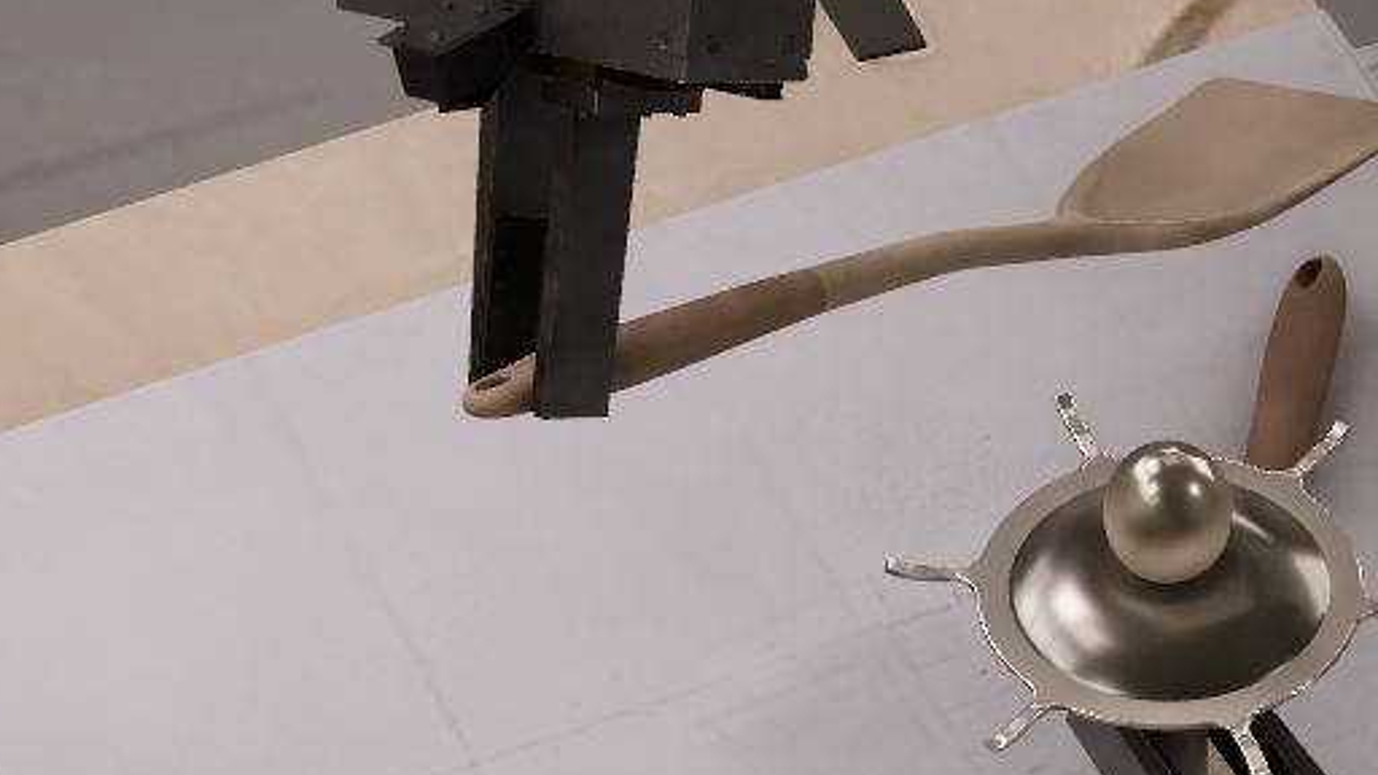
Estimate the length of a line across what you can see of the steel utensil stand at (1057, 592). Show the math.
True span ≈ 10.9 cm
Edge pixels: (891, 574), (1359, 625)
Apparent span = √((1359 - 891)² + (625 - 574)²) = 471 px
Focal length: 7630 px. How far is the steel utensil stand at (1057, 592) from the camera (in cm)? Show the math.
Depth = focal length × true span / apparent span = 7630 × 10.9 / 471 = 176.6 cm
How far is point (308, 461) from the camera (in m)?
2.374
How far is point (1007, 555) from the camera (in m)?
1.781
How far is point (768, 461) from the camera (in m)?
2.357
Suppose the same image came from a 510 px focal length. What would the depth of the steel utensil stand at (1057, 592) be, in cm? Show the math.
Depth = focal length × true span / apparent span = 510 × 10.9 / 471 = 11.8 cm
